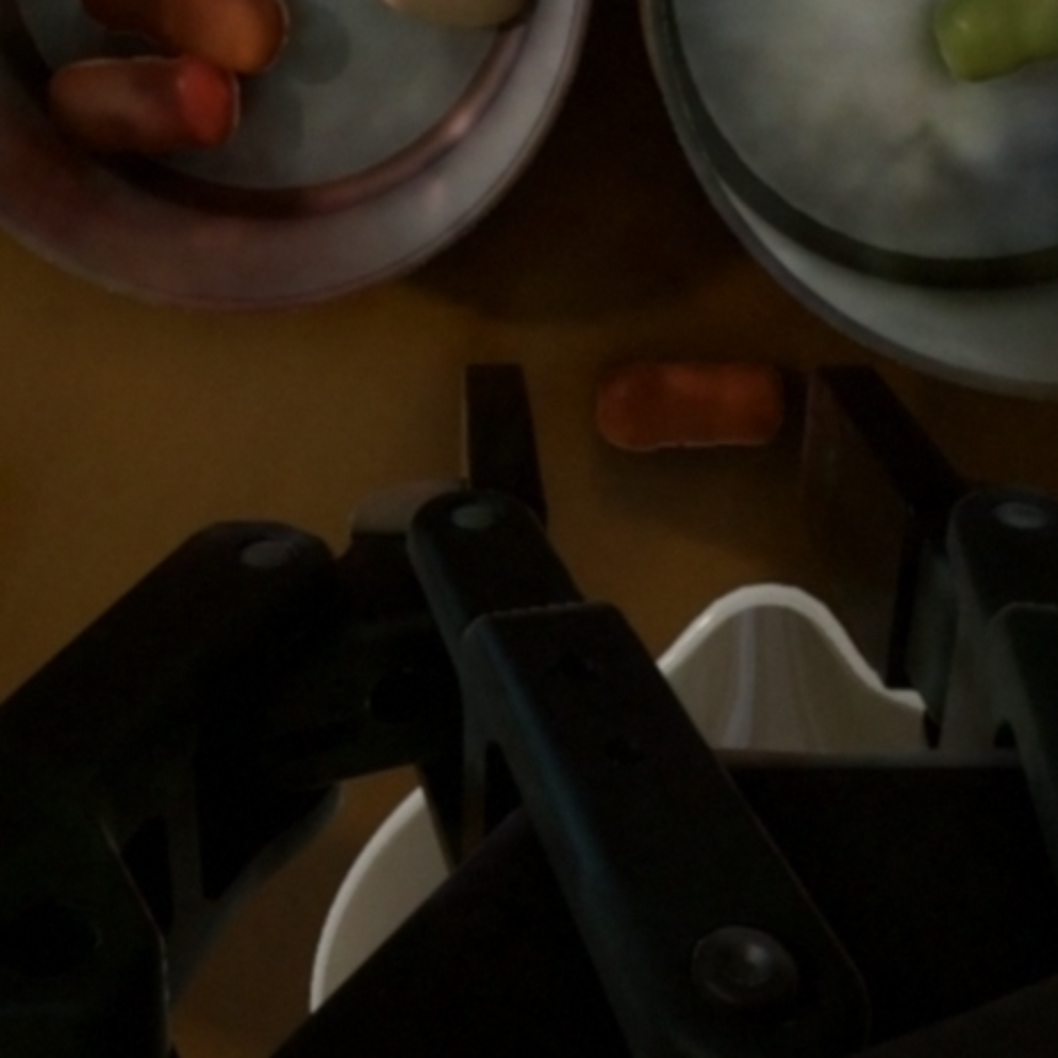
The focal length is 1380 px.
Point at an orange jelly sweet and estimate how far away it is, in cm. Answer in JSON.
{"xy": [736, 408], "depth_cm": 17.8}
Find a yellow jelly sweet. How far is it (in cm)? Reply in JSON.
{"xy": [1011, 35], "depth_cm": 15.4}
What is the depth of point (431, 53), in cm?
16.9
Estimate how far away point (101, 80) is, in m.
0.16
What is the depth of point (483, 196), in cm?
14.4
